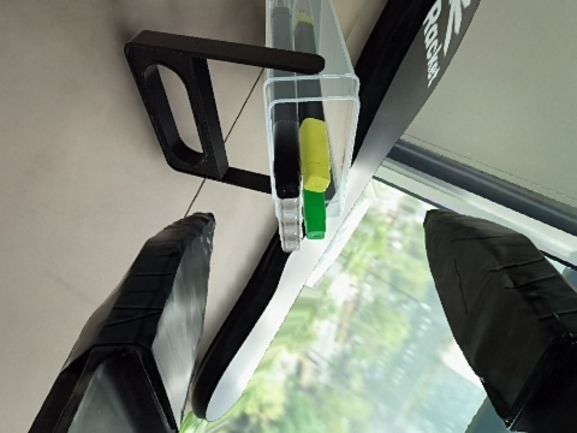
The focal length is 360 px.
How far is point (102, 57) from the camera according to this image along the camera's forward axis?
16.3 cm

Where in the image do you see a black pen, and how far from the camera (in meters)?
(284, 128), 0.141 meters

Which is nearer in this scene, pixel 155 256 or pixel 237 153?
pixel 155 256

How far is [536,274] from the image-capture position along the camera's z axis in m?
0.067

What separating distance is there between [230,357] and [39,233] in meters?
0.274

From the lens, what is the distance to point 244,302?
408mm

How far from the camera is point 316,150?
0.460ft

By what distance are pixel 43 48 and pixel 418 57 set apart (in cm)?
34.8

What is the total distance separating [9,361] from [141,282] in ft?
0.660

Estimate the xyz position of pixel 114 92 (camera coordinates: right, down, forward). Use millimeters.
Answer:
(-85, -61, 176)

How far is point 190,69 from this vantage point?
0.531 ft

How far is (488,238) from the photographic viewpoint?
77 millimetres

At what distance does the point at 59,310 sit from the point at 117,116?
122mm

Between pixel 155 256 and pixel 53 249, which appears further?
pixel 53 249

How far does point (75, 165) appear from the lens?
6.98 inches

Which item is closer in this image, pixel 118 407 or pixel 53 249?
pixel 118 407

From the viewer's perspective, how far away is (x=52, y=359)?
8.97 inches

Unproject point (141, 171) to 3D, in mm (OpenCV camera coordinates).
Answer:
(-87, -27, 213)
